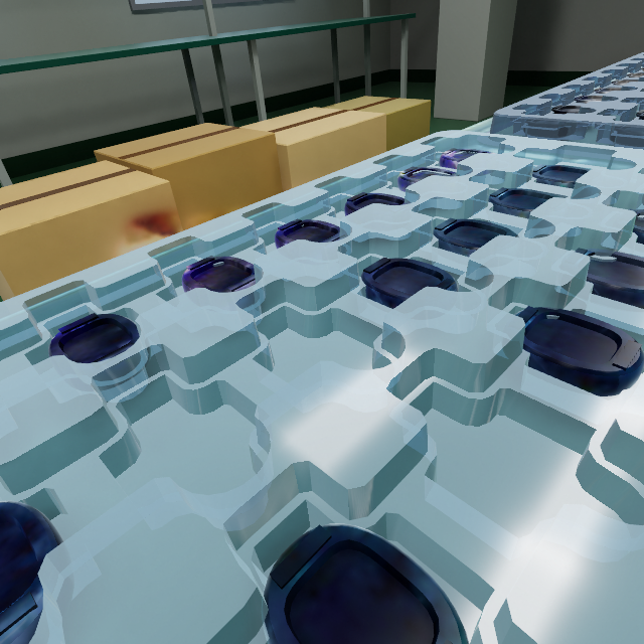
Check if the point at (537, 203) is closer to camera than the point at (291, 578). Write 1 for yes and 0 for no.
0

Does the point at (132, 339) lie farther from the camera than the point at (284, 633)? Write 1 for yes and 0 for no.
1

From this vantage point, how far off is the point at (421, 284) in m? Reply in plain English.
Roughly 0.141 metres.

